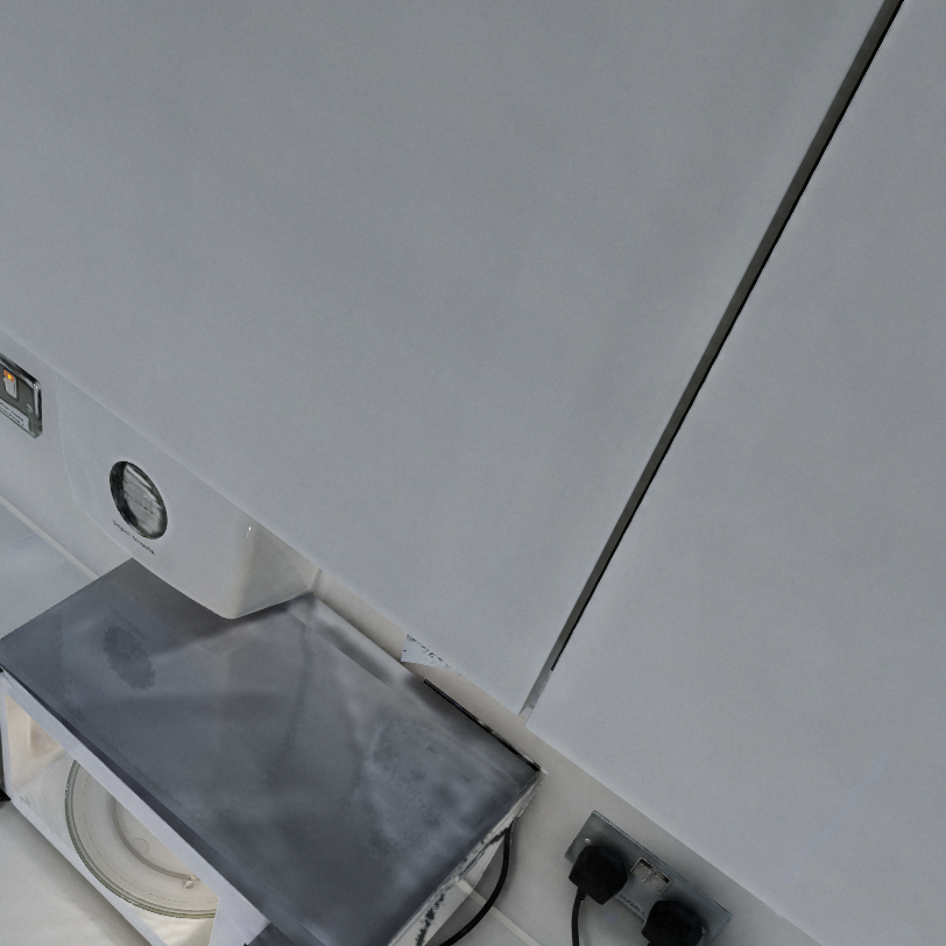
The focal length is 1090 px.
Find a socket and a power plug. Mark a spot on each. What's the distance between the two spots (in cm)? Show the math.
Socket: pixel (595, 832), depth ≈ 99.6 cm
Power plug: pixel (599, 875), depth ≈ 98.7 cm
Difference in the image plane ≈ 3.7 cm
Depth difference = 99.6 − 98.7 = 0.9 cm
Straight-line distance = √(difference in the image plane² + depth difference²) = √(3.7² + 0.9²) = 3.8 cm
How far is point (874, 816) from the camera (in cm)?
43.4
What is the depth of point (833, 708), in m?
0.42
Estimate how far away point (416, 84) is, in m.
0.40
